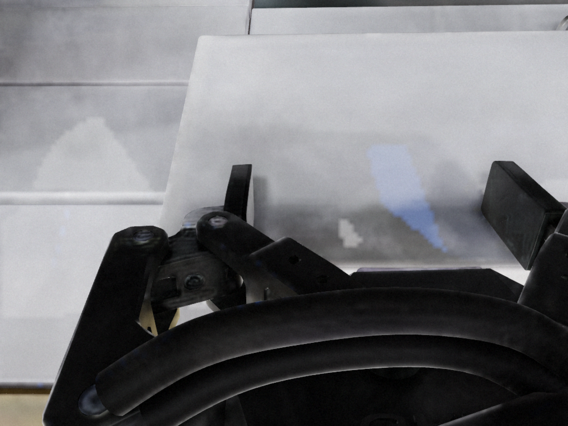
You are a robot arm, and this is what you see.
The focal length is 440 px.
- Estimate the distance between the camera and the spot at (212, 168).
- 18.1 centimetres
- Find the depth of the spot at (310, 226).
- 16.3 centimetres
- Please report the distance between the lens and the spot at (87, 11).
- 51.8 centimetres
- Estimate the camera's range to the spot at (371, 156).
- 18.3 centimetres
- How far away does the spot at (10, 176) sit from the point where this was shot?
- 37.2 centimetres
- Q: distance between the spot at (310, 226) and the spot at (212, 168)?
- 4.9 centimetres
- Distance of the spot at (87, 11) relative to the spot at (10, 176)?
- 25.2 centimetres
- how far apart the spot at (371, 156) and the spot at (323, 179)
- 2.4 centimetres
